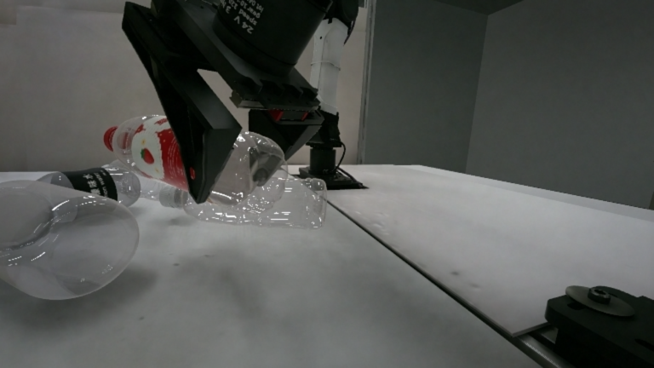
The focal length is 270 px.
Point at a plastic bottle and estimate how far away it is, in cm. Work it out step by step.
Pixel: (266, 177)
Edges: (235, 212), (272, 140)
Span in the image = sqrt((272 - 235)**2 + (212 - 140)**2) = 81 px
Actual span ~ 6.0 cm
Depth = focal length * actual span / span in the image = 270 * 6.0 / 81 = 20.0 cm
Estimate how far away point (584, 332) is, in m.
0.15
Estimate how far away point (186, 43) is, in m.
0.17
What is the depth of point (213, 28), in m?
0.16
